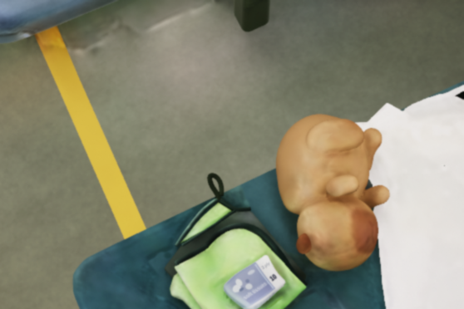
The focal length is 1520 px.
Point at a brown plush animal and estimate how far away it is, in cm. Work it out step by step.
Pixel: (328, 228)
Opposite edges: (323, 114), (344, 269)
Size in pixels = √((344 - 323)² + (269 - 114)²) = 156 px
Real size ≈ 21.2 cm
Depth = focal length × real size / size in pixels = 1520 × 21.2 / 156 = 206.6 cm
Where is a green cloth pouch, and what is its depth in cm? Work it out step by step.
Pixel: (234, 233)
Opposite edges: (185, 303), (263, 225)
Size in pixels = √((263 - 185)² + (303 - 225)²) = 110 px
Real size ≈ 15.9 cm
Depth = focal length × real size / size in pixels = 1520 × 15.9 / 110 = 219.7 cm
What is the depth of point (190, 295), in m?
2.082
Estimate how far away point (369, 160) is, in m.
2.101
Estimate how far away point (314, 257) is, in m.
2.051
